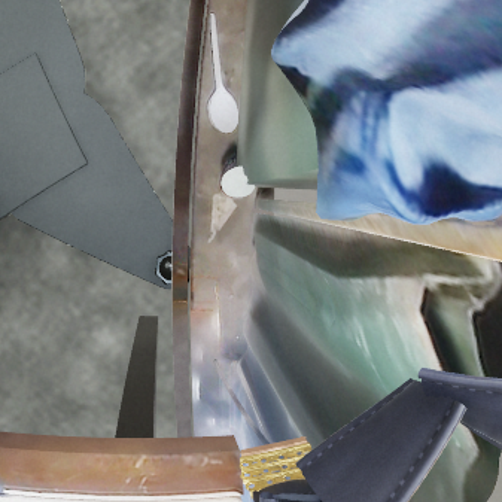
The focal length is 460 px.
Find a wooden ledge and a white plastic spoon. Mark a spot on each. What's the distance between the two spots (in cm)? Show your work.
Wooden ledge: at (209, 306), depth ≈ 55.0 cm
White plastic spoon: at (224, 122), depth ≈ 54.0 cm
Offset across the image ≈ 22.4 cm
Depth offset = 55.0 - 54.0 = 1.0 cm
Straight-line distance = sqrt(offset across the image^2 + depth offset^2) = sqrt(22.4^2 + 1.0^2) = 22.4 cm
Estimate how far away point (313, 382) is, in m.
0.311
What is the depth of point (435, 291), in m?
0.171
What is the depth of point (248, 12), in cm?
53.5
